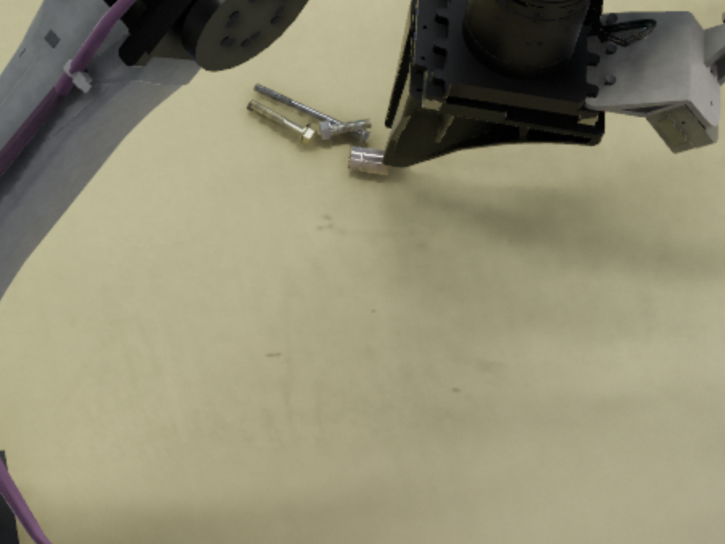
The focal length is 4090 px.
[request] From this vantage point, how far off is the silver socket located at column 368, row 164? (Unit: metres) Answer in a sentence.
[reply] The silver socket located at column 368, row 164 lies at roughly 2.11 m from the camera.
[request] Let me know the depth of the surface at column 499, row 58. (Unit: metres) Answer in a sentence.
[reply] The distance from the camera to the surface at column 499, row 58 is 2.00 m.
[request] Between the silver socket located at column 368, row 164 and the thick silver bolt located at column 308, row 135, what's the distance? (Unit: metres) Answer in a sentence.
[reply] As the crow flies, the silver socket located at column 368, row 164 to the thick silver bolt located at column 308, row 135 is 0.03 m.
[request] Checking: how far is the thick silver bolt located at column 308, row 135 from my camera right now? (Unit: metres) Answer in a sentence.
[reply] In this image, the depth of the thick silver bolt located at column 308, row 135 is roughly 2.12 m.
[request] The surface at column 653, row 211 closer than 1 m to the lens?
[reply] No.
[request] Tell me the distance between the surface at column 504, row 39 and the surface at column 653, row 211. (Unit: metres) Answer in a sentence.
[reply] Measured point to point, the surface at column 504, row 39 and the surface at column 653, row 211 are 0.19 m apart.
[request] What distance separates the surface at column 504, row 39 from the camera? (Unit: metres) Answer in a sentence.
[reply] Relative to the camera, the surface at column 504, row 39 sits at a depth of 1.99 m.
